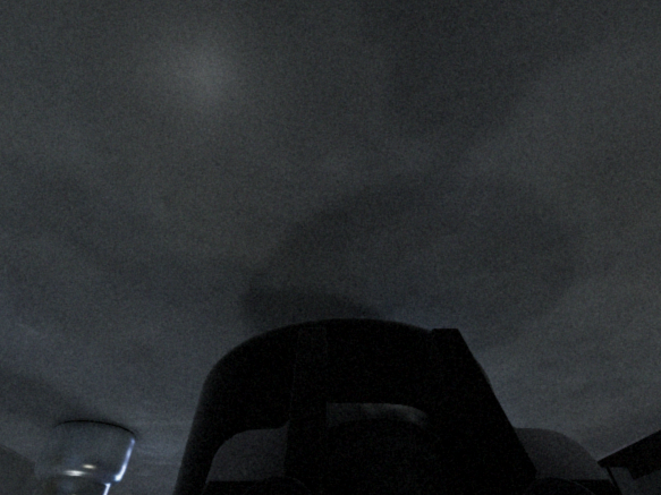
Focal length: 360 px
1. Is the silver container at (76, 491) nearer to the point the photo was taken from than the surface at (374, 73)?
no
2. Is the small round container at (76, 449) nearer to the point the photo was taken from than the surface at (150, 207)?
no
3. Is the surface at (649, 321) nearer to the point the photo was taken from than the surface at (290, 142)?
no
4. Is the surface at (89, 452) nearer to the point the photo was taken from than the surface at (380, 404)?
no
5. So how far away from us is the surface at (77, 349) in this picture?
26.2 cm
